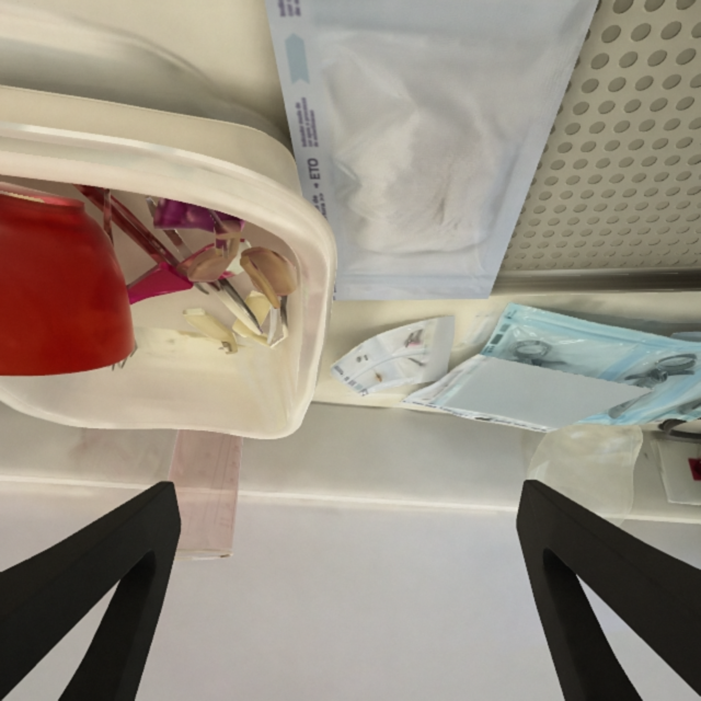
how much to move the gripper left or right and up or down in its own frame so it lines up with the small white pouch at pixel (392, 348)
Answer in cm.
right 3.7 / down 8.5
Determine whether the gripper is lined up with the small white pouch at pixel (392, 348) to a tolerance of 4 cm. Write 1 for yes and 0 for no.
0
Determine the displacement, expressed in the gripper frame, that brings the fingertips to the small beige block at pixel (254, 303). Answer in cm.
left 6.1 / down 2.5 / forward 21.2
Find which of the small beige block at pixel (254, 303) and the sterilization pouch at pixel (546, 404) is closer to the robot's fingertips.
small beige block
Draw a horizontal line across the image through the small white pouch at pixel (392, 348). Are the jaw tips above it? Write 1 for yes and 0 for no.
0
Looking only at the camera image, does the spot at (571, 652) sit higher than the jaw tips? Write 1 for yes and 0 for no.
0
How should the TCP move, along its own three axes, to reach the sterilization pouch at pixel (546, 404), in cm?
right 19.1 / down 16.2 / forward 30.8
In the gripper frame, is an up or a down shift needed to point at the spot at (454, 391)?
down
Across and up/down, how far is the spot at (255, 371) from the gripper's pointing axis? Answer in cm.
left 8.0 / down 11.3
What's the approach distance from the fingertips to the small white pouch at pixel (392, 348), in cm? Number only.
27.2
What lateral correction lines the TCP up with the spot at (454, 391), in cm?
right 10.3
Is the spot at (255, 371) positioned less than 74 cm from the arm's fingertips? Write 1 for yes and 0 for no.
1
